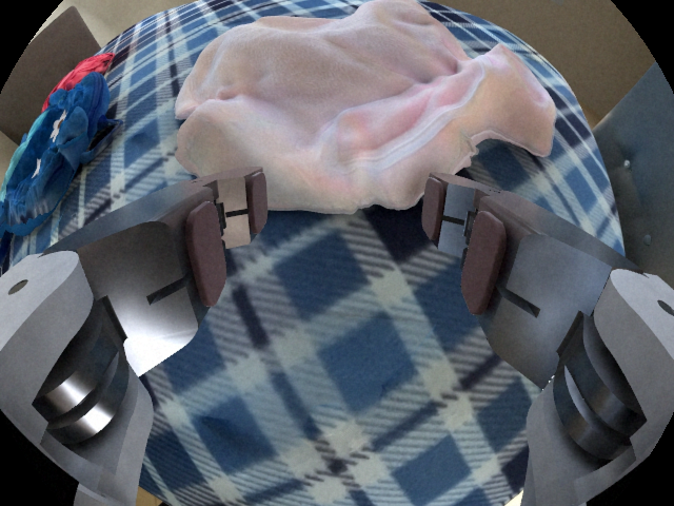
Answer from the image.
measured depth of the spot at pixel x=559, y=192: 19.1 cm
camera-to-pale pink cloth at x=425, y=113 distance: 15.2 cm
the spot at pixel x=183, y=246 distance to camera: 5.7 cm
